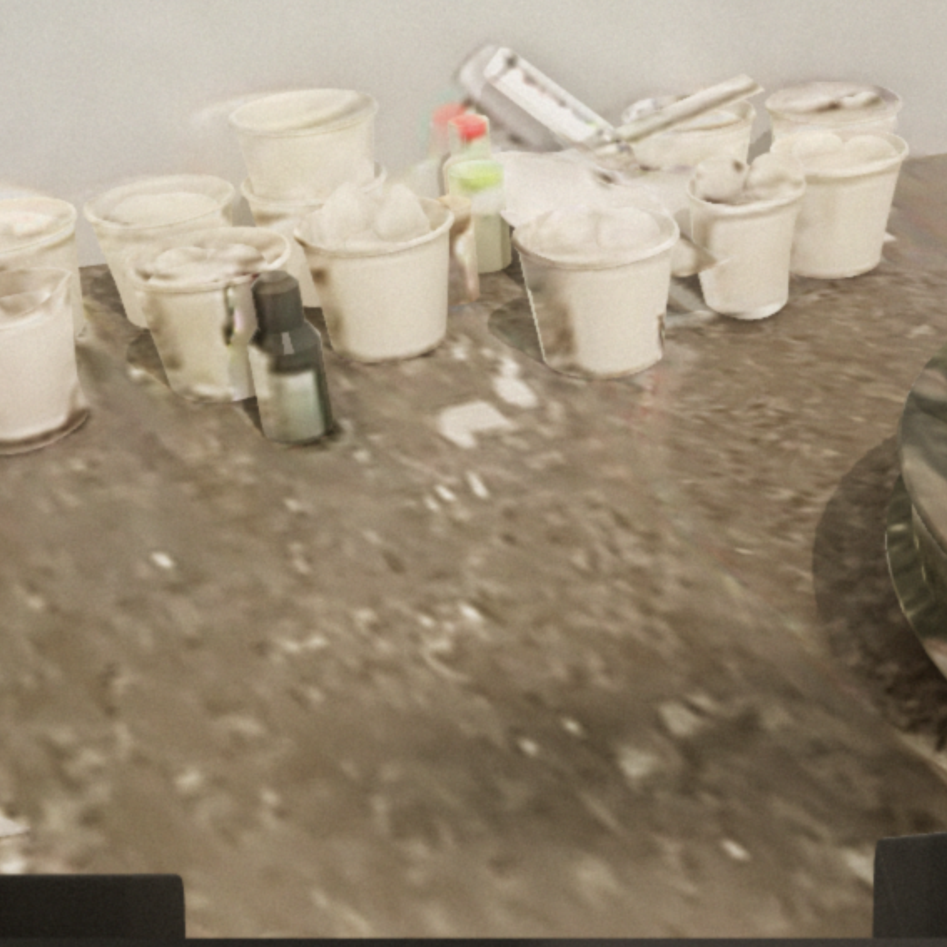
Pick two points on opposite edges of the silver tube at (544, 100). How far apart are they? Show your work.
Actual size ≈ 7.9 cm
Opposite edges: (491, 60), (637, 170)
Apparent size = √((637 − 491)² + (170 − 60)²) = 183 px
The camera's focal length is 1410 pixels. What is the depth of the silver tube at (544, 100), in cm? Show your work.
Distance = focal length × actual size / apparent size = 1410 × 7.9 / 183 = 60.9 cm
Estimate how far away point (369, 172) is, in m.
0.569
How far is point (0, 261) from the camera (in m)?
0.533
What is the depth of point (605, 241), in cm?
49.5
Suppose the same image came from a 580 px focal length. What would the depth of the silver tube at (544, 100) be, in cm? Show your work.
Distance = focal length × actual size / apparent size = 580 × 7.9 / 183 = 25.0 cm
